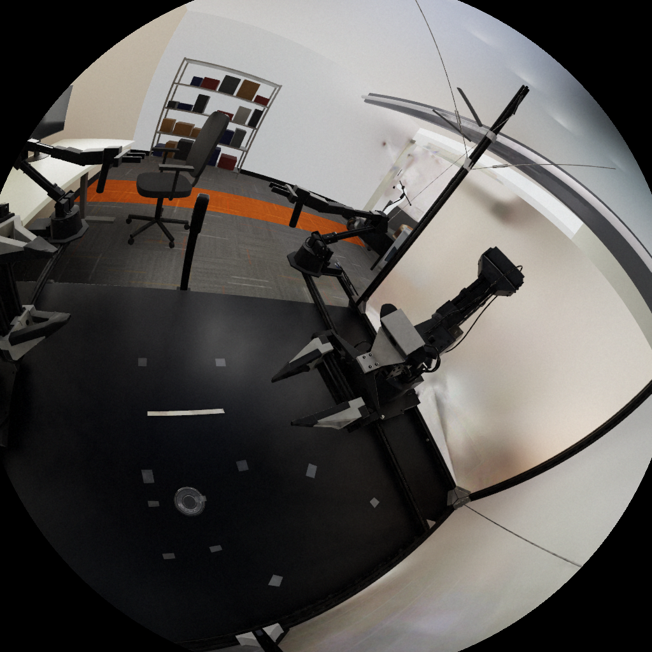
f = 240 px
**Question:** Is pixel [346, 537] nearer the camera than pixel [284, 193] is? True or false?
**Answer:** true

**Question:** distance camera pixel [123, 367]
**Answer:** approximately 34.5 centimeters

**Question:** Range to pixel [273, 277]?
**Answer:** approximately 205.4 centimeters

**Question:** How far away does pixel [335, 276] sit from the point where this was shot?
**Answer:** approximately 92.5 centimeters

